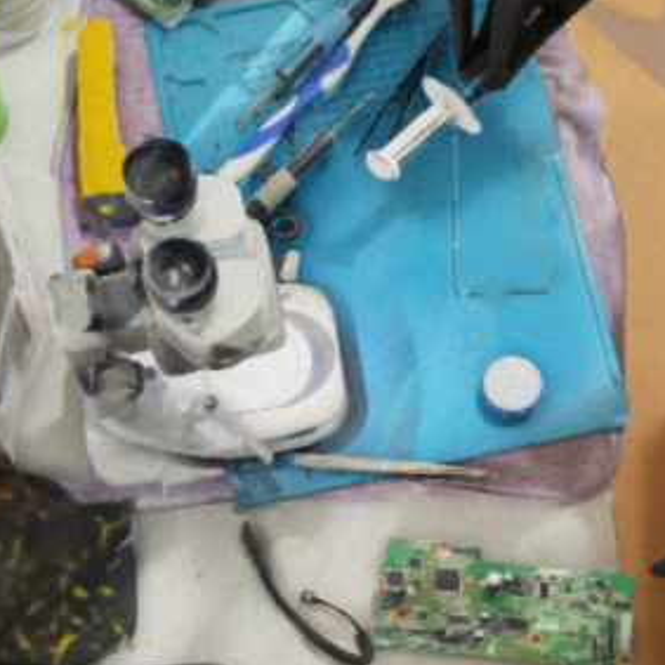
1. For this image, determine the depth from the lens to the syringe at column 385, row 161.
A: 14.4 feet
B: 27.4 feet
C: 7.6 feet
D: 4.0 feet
D: 4.0 feet
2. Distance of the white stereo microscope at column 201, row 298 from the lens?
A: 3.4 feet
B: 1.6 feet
A: 3.4 feet
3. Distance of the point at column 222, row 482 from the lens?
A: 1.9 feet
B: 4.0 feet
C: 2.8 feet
B: 4.0 feet
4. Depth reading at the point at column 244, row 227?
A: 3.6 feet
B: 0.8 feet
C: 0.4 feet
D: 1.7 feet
A: 3.6 feet
